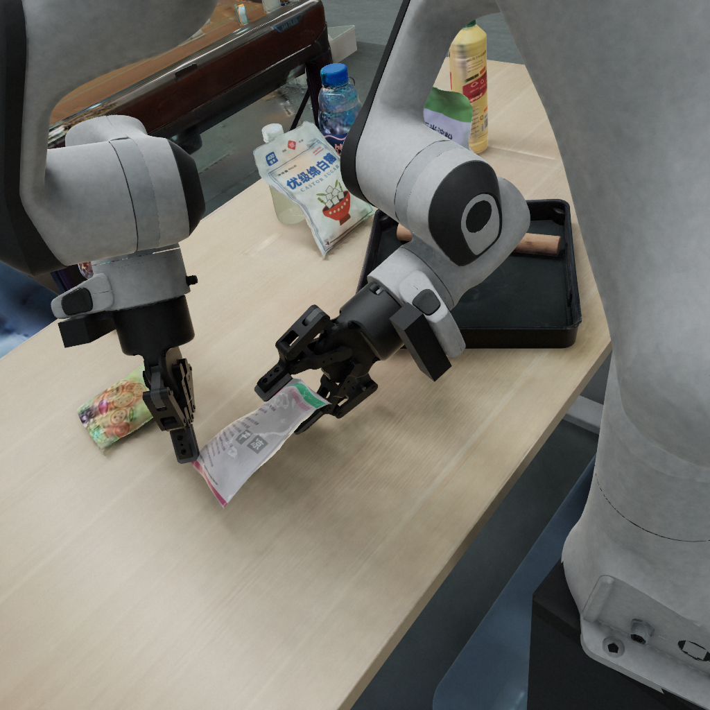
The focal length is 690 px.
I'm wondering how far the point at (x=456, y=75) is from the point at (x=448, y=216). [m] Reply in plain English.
Best guess: 0.567 metres.
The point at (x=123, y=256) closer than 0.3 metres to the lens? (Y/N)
N.
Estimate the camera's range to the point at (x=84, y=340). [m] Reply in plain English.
Around 0.670 metres.
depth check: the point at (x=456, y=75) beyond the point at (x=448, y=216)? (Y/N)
Y.
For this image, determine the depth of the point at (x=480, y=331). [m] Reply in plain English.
Depth: 0.823 metres.
